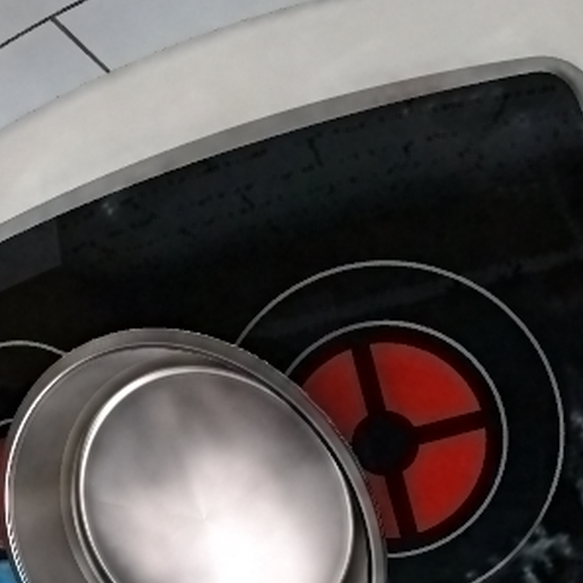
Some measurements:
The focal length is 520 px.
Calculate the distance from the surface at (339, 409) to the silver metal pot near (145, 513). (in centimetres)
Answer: 6.2 cm
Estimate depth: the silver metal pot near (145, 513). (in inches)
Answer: 5.2 in
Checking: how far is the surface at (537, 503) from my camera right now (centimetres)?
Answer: 11.2 cm
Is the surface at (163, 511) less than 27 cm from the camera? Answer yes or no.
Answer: Yes
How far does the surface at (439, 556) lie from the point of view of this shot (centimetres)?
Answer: 11.6 cm
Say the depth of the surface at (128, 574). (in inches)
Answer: 5.2 in
